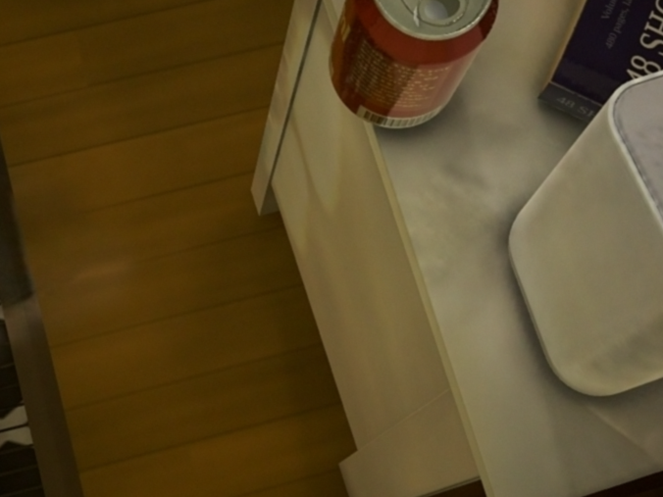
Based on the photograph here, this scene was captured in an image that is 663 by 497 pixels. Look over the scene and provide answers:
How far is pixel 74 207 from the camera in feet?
4.680

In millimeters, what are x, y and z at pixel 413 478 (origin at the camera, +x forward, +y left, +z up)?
(1058, -55, -156)

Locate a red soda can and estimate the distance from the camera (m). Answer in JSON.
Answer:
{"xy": [410, 18], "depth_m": 0.664}

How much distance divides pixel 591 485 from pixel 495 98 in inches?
7.78

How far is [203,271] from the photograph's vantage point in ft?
4.681

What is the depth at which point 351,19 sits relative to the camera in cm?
68.7

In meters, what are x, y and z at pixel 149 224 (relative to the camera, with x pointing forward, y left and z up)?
(1.430, 0.166, 0.021)

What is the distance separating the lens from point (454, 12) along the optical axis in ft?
2.469

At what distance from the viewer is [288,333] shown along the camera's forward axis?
1.423 m

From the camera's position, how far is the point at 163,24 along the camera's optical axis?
57.86 inches

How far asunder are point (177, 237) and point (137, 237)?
0.116ft

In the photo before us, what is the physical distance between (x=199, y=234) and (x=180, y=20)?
20.7 centimetres

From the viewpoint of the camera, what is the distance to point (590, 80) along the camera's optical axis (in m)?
0.764

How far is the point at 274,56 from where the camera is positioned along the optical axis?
1.475 m

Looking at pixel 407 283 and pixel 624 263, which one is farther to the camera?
pixel 407 283

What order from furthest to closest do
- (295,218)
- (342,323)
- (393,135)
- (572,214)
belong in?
(295,218) > (342,323) > (393,135) > (572,214)

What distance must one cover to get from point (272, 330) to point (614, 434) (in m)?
0.693

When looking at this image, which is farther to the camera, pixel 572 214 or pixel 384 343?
pixel 384 343
